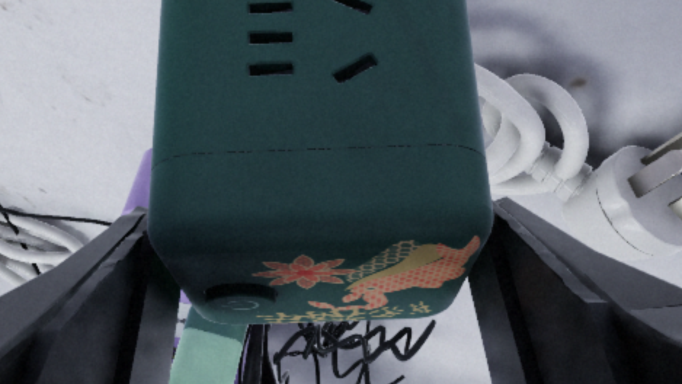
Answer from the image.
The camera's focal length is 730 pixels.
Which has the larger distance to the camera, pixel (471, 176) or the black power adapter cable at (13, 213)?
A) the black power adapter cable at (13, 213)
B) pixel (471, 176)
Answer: A
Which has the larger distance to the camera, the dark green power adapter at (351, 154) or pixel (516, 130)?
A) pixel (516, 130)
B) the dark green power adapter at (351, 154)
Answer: A
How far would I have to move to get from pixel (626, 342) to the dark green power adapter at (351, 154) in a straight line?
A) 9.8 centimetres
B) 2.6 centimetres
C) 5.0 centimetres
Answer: C
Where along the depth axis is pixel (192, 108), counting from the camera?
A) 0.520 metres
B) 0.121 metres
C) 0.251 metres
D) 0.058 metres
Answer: B
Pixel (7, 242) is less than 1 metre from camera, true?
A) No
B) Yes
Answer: B
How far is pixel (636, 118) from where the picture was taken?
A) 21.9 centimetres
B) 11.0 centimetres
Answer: A
